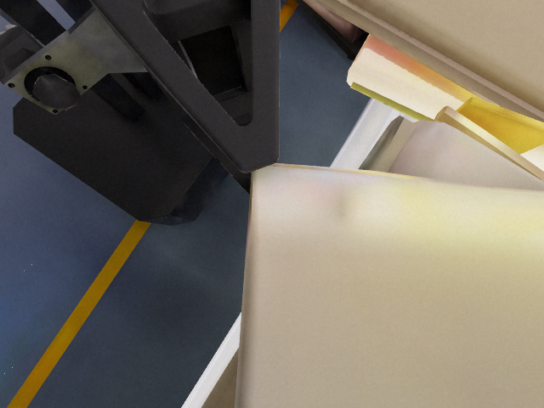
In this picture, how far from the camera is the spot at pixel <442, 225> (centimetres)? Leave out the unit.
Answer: 9.7
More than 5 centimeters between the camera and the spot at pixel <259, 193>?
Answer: Yep.
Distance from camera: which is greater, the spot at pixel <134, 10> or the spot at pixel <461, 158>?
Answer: spot at pixel <461, 158>
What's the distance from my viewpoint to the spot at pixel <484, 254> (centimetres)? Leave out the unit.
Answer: 9.5
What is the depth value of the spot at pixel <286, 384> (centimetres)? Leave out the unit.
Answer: 8.8
